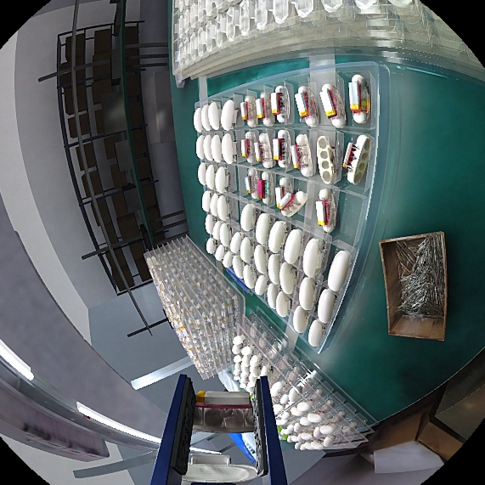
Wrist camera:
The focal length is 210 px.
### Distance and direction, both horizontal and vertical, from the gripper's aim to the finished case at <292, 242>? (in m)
0.092 m to the right / 0.004 m up

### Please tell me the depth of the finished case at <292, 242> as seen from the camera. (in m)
0.305 m

